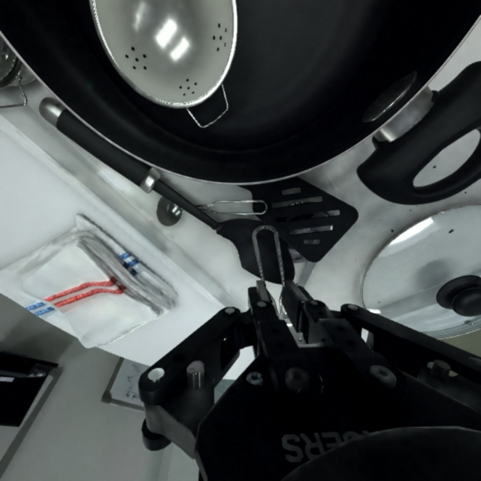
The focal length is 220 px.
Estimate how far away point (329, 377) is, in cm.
7.5
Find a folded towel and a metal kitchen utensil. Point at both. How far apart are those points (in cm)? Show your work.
Folded towel: pixel (93, 310), depth ≈ 31.7 cm
Metal kitchen utensil: pixel (176, 44), depth ≈ 18.1 cm
Difference in the image plane ≈ 31.2 cm
Depth difference = 31.7 − 18.1 = 13.6 cm
Distance = √(difference in the image plane² + depth difference²) = √(31.2² + 13.6²) = 34.0 cm
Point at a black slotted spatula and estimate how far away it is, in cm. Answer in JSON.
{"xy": [313, 255], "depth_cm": 26.1}
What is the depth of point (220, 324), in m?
0.104
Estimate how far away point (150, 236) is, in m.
0.273
